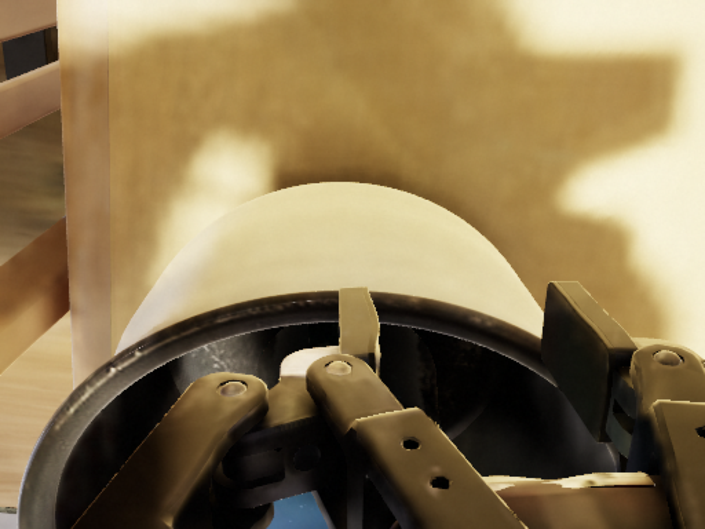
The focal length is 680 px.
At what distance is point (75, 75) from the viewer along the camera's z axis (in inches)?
12.56

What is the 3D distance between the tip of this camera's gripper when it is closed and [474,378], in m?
0.24

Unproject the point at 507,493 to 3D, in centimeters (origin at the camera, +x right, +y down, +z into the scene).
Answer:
(2.2, 3.2, 9.5)

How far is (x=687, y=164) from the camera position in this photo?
34.6cm

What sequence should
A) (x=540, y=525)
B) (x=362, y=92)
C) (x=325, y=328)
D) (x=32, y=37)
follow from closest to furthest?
(x=540, y=525) < (x=325, y=328) < (x=362, y=92) < (x=32, y=37)

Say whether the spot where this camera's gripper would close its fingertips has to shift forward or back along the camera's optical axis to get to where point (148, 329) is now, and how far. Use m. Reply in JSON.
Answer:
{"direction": "forward", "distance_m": 0.081}

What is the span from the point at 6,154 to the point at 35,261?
0.85 metres

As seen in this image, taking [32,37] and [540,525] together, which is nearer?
[540,525]

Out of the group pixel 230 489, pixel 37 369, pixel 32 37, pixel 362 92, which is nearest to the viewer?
pixel 230 489

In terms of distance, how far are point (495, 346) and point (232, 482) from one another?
4.61 inches

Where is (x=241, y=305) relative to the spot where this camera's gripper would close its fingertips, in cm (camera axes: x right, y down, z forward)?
(-5.9, -0.1, 3.4)

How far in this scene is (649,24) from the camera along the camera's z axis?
1.027ft

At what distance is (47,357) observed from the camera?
133.2 cm

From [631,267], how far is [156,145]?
259 mm

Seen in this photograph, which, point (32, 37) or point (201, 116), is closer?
point (201, 116)

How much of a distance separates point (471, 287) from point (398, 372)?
3.86 inches

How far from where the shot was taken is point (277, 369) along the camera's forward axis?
13.84 inches

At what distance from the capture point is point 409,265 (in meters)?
0.25

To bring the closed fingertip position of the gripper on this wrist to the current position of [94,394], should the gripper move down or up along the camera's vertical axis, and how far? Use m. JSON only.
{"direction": "down", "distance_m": 0.028}

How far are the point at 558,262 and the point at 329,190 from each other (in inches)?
5.50

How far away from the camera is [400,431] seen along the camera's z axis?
9.7cm

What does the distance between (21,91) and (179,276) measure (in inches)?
6.96

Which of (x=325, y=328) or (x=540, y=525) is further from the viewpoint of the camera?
(x=325, y=328)

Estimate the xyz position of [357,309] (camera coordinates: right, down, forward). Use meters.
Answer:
(0.001, 0.010, 0.151)

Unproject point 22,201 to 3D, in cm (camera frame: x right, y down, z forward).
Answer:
(-56.9, -10.8, 117.7)

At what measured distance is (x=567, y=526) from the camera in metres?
0.09

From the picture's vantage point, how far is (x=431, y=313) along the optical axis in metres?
0.21
